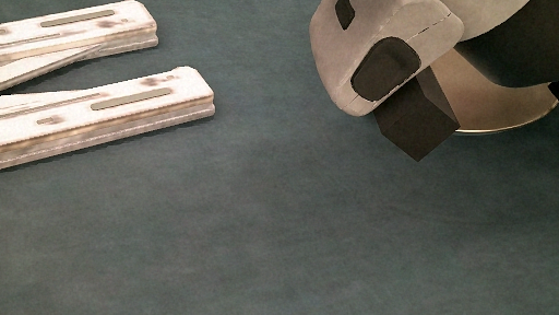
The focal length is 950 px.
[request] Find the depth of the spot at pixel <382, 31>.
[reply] 39.0 centimeters
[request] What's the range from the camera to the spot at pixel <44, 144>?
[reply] 47.3 centimeters
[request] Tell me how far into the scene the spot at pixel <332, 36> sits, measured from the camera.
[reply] 42.5 centimeters
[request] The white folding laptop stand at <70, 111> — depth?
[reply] 48.4 centimeters
